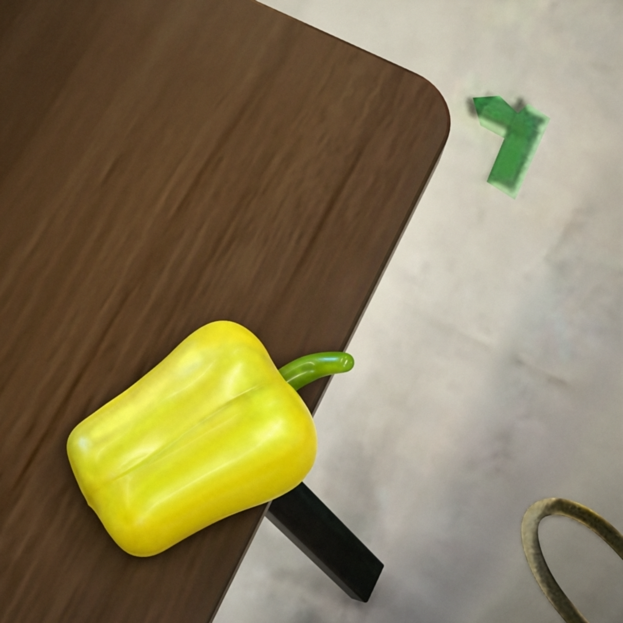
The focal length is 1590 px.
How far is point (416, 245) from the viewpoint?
4.009 ft

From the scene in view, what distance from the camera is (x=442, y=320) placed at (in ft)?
3.94

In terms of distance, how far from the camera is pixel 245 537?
41.6cm

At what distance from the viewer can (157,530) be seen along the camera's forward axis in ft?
1.25

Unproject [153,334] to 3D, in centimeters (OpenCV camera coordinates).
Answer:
(-4.3, 0.6, 43.4)

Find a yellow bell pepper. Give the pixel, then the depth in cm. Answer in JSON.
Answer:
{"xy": [162, 454], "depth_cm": 38.1}

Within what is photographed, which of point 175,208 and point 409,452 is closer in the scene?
point 175,208

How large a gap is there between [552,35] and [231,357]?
3.186ft

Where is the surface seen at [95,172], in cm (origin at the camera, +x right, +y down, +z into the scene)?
(-6.1, -3.9, 45.0)

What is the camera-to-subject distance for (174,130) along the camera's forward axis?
457mm

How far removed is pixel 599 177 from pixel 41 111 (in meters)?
0.86

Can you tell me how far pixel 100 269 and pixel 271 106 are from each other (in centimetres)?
7.1

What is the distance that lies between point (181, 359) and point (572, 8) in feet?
3.25

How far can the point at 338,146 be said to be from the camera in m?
0.46

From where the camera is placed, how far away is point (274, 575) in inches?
44.09

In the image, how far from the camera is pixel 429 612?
1.12 metres

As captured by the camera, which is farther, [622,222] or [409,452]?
[622,222]

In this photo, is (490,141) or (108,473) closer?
(108,473)
